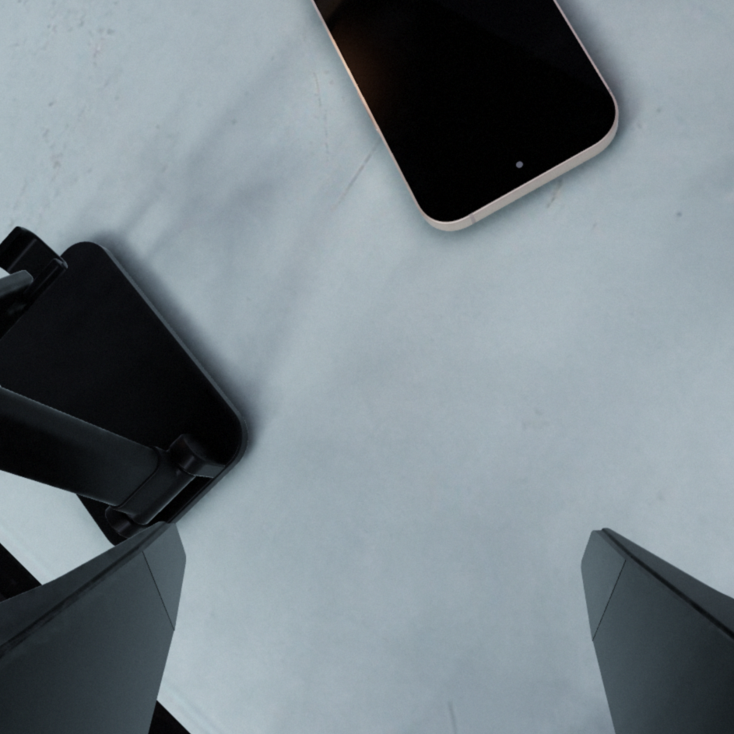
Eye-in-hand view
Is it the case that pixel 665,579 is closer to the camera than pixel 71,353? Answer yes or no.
Yes.
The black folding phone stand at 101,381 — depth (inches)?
12.4 inches.
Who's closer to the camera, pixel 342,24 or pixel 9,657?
Pixel 9,657.
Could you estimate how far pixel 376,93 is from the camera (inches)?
11.6 inches.
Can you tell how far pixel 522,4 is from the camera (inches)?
11.2 inches.
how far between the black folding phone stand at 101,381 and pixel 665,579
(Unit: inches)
9.9 inches.
